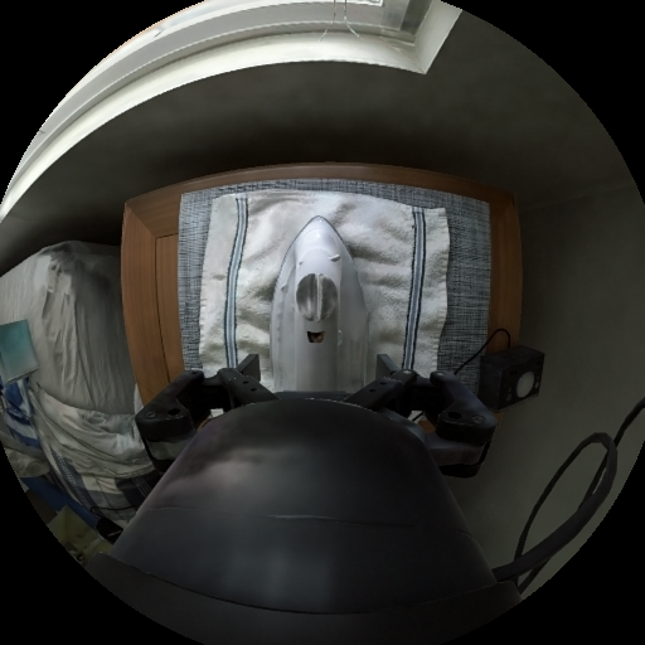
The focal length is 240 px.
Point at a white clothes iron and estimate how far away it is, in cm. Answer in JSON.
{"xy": [308, 320], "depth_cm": 15.6}
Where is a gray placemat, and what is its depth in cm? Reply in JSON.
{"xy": [454, 348], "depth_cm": 29.7}
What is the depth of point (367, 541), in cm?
1.6
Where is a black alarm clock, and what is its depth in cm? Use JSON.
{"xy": [523, 379], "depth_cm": 23.4}
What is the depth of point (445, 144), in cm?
27.0
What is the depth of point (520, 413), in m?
0.50
